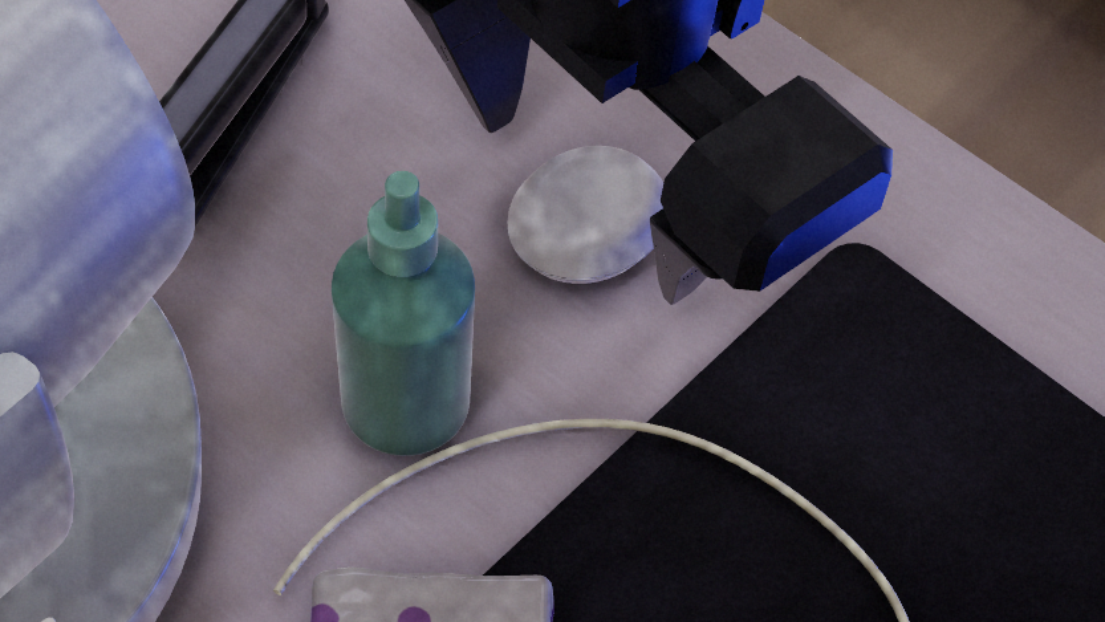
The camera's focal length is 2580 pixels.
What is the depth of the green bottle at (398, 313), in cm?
78.7
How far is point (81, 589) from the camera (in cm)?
77.0
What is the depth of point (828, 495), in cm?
81.9
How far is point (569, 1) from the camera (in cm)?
74.6
